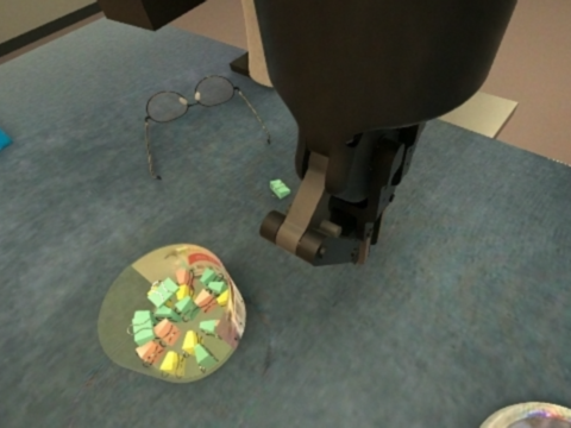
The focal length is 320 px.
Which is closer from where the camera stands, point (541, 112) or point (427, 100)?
point (427, 100)

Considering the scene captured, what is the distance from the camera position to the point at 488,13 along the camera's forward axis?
70 millimetres

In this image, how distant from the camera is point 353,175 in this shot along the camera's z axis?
0.366 ft

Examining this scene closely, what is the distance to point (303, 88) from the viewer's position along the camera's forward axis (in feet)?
0.30

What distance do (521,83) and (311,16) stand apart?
6.456 ft

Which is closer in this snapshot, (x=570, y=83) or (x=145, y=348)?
(x=145, y=348)

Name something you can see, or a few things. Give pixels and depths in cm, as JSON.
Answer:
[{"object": "eyeglasses", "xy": [220, 92], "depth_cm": 45.5}, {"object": "binder clip", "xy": [150, 348], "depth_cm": 24.4}]

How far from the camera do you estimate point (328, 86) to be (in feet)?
0.28

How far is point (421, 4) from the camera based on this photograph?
0.06m

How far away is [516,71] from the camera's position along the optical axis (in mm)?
1594

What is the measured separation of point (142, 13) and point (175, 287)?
0.21 metres

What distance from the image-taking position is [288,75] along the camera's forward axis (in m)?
0.09

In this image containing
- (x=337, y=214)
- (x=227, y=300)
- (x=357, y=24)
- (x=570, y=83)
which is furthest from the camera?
(x=570, y=83)

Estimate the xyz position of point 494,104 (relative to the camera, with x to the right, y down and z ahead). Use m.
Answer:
(0.298, -0.157, 0.440)

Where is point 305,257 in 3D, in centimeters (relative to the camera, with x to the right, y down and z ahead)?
(0.7, 1.5, 11.2)

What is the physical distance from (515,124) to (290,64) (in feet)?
5.53

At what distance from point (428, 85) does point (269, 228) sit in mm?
69

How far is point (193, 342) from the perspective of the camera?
0.24 meters
